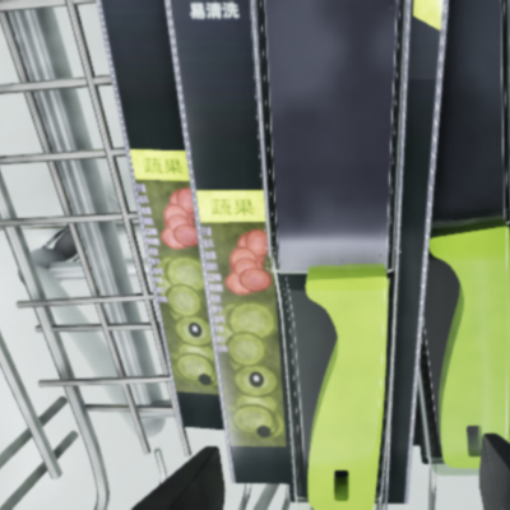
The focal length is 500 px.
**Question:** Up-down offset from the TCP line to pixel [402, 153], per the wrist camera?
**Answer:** 0.055 meters up

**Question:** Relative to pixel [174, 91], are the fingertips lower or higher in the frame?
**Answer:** lower

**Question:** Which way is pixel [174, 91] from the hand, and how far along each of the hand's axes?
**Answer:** 0.060 meters left, 0.072 meters up, 0.089 meters forward

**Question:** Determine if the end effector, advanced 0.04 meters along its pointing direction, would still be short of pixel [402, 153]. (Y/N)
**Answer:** Y

